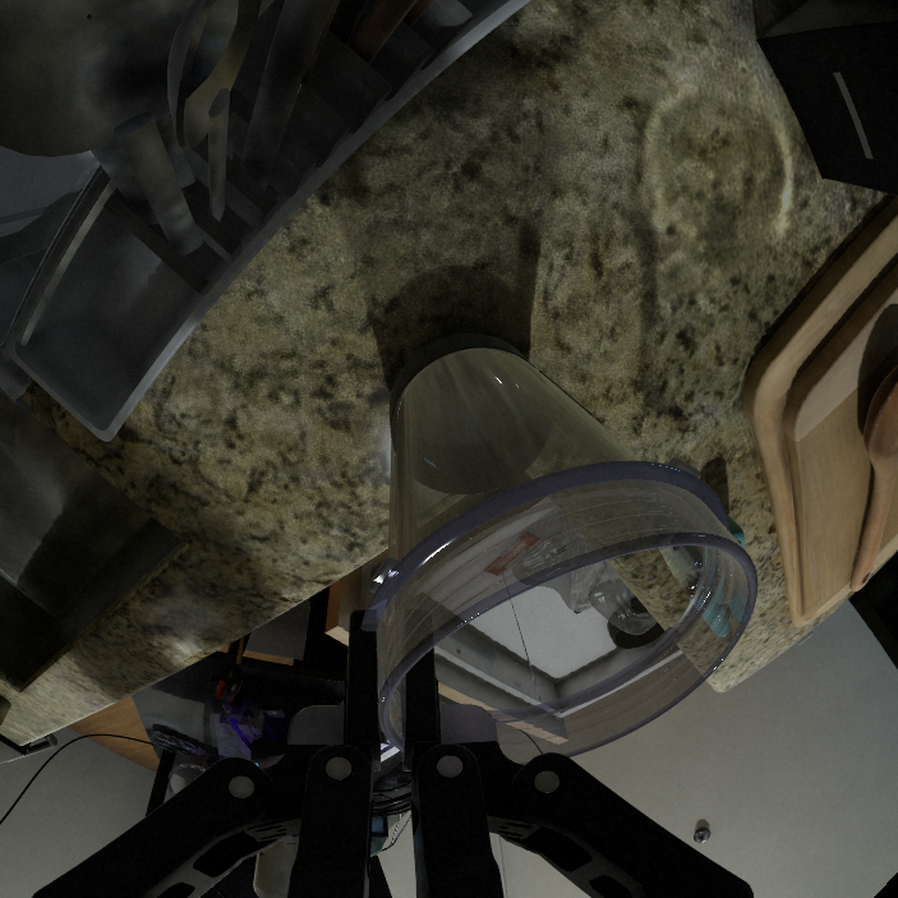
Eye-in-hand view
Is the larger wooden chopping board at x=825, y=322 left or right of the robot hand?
Easy: right.

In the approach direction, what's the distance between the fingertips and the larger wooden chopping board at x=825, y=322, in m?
0.132 metres or so.

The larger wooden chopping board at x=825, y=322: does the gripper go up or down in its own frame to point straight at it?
Move up.

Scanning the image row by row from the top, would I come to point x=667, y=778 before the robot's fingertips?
No.

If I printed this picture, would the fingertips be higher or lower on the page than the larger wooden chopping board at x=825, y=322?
In the picture, the fingertips appear lower than the larger wooden chopping board at x=825, y=322.

